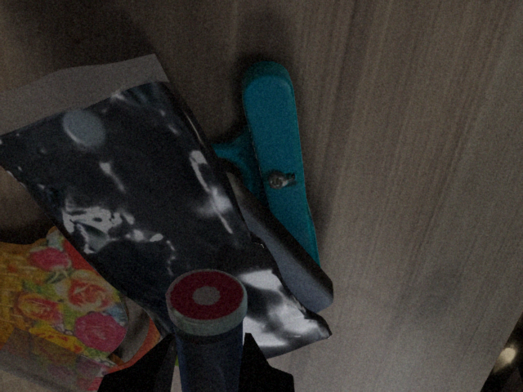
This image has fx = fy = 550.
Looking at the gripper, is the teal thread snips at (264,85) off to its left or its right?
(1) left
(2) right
(2)
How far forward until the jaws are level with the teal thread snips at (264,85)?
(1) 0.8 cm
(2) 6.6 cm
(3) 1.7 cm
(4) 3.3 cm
(4)
